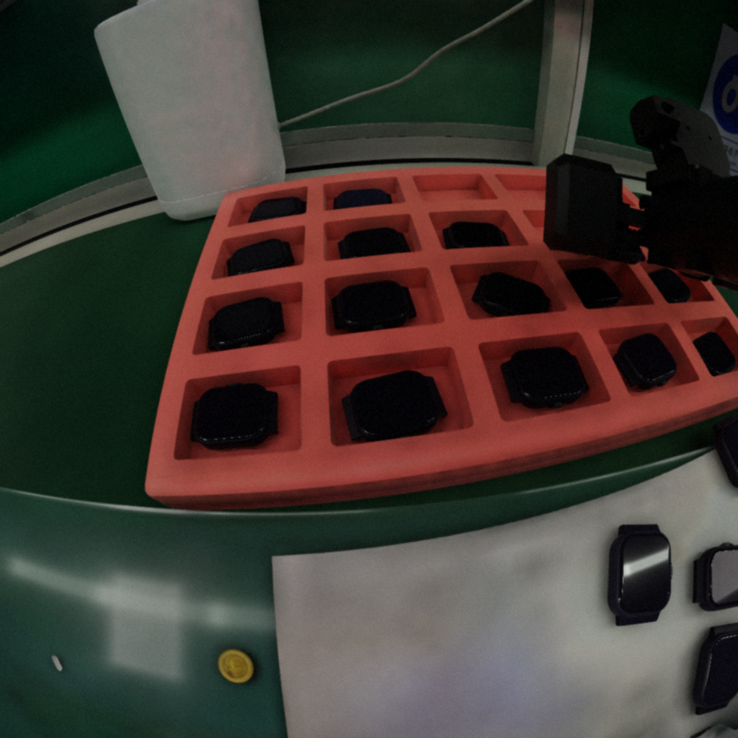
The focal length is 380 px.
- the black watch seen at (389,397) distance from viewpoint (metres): 0.23
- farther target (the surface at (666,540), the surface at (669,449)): surface at (669,449)
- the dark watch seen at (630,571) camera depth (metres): 0.15
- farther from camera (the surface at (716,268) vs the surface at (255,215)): surface at (255,215)
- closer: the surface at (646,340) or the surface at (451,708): surface at (451,708)
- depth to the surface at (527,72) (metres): 0.37
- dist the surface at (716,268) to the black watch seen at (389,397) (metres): 0.21
